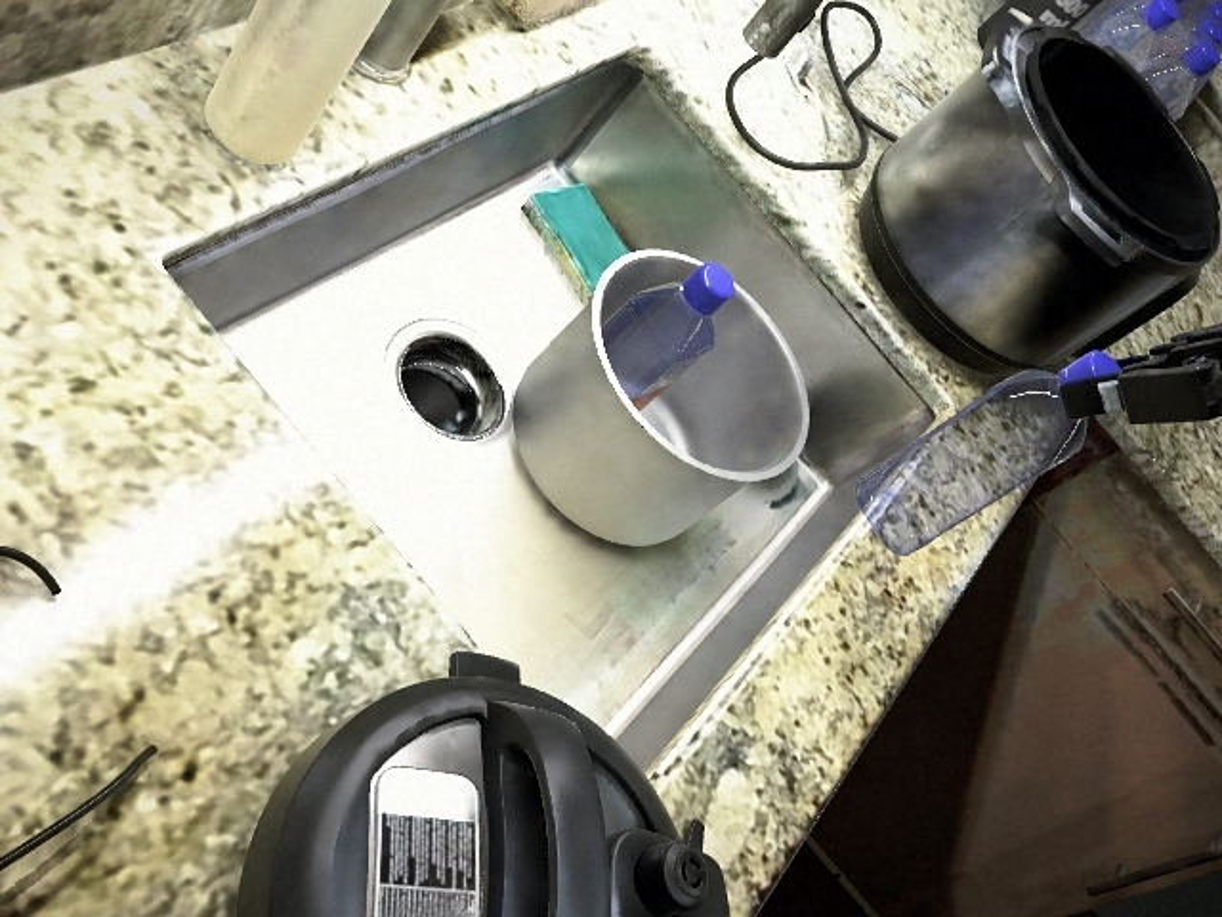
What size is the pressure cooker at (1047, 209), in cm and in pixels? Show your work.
Physical size ~ 29.0 cm
Endpoints: (931, 343), (1153, 88)
Size in pixels = sqrt((1153 - 931)**2 + (343 - 88)**2) = 338 px
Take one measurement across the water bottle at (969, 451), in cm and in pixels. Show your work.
Physical size ~ 5.8 cm
Endpoints: (949, 418), (998, 500)
Size in pixels = sqrt((998 - 949)**2 + (500 - 418)**2) = 96 px
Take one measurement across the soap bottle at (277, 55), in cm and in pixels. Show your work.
Physical size ~ 5.9 cm
Endpoints: (240, 33), (335, 91)
Size in pixels = sqrt((335 - 240)**2 + (91 - 33)**2) = 111 px
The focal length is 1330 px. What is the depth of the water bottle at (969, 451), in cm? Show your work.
Depth = focal length * physical size / size in pixels = 1330 * 5.8 / 96 = 80.4 cm
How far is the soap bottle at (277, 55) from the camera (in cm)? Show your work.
Depth = focal length * physical size / size in pixels = 1330 * 5.9 / 111 = 70.7 cm
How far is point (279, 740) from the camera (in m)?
0.63
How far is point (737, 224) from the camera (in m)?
1.13
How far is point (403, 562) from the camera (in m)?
0.71
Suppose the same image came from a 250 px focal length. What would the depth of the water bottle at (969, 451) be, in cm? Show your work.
Depth = focal length * physical size / size in pixels = 250 * 5.8 / 96 = 15.1 cm
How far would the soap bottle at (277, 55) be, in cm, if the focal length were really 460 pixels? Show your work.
Depth = focal length * physical size / size in pixels = 460 * 5.9 / 111 = 24.5 cm
